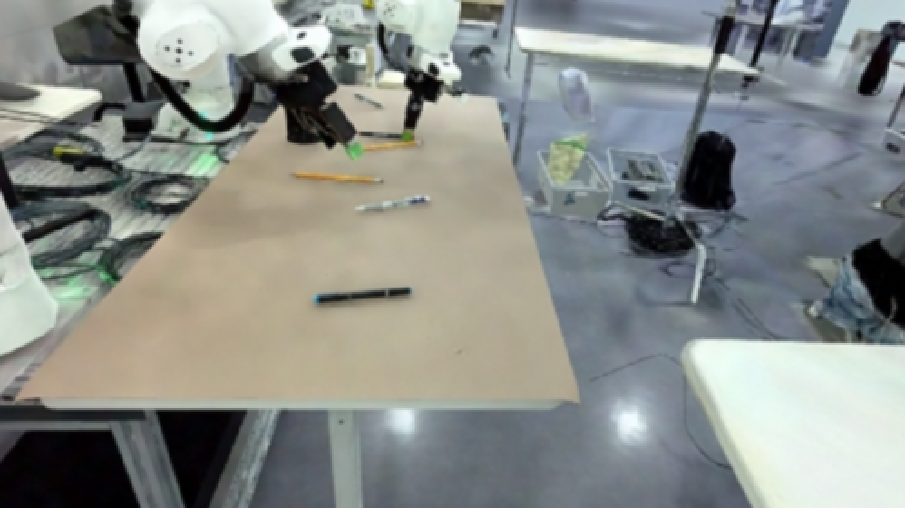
Confirm or deny: the box at (592, 189) is wider than 0.2m.
Yes.
So how far away from us is the box at (592, 189) in this picture (meters)? Number only.
2.82
